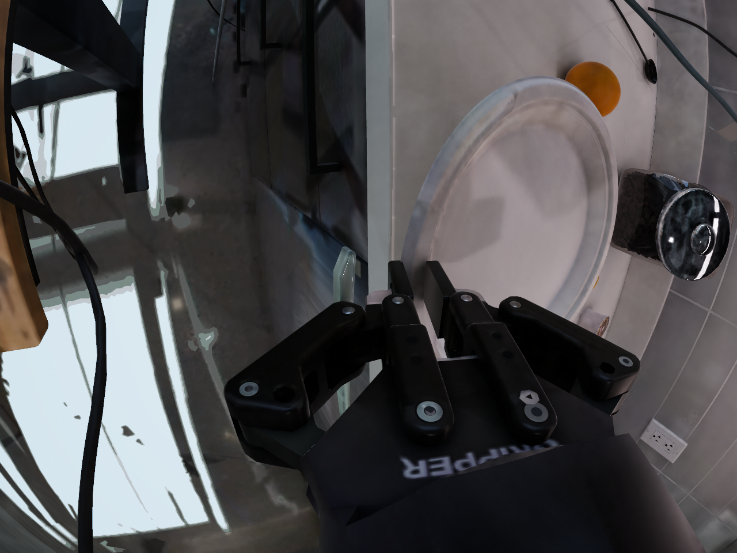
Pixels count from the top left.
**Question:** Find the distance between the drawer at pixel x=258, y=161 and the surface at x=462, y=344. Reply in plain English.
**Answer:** Straight-line distance, the drawer at pixel x=258, y=161 to the surface at x=462, y=344: 31.0 in.

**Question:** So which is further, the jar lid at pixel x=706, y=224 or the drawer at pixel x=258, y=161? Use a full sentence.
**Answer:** Given the jar lid at pixel x=706, y=224 and the drawer at pixel x=258, y=161, the farther one from the lens is the drawer.

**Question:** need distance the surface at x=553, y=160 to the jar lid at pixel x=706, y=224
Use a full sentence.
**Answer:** The surface at x=553, y=160 and the jar lid at pixel x=706, y=224 sit about 12.4 in from each other.

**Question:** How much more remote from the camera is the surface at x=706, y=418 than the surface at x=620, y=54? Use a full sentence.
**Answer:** Along the depth axis, the surface at x=706, y=418 lies beyond the surface at x=620, y=54 by 3.8 in.

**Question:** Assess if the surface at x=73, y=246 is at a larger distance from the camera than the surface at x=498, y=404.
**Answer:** yes

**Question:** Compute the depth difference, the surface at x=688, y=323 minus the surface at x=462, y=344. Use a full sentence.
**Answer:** In this image, the surface at x=688, y=323 is behind the surface at x=462, y=344 by roughly 13.5 in.

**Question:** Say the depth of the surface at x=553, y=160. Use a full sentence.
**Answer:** Measured from the camera, the surface at x=553, y=160 is 8.1 in away.

